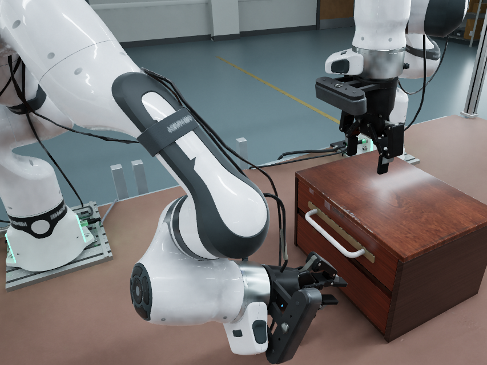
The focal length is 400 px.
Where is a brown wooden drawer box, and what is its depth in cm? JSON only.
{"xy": [448, 234], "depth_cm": 71.5}
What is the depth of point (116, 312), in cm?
83.0
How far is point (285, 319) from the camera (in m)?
0.557
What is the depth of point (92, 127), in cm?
49.5
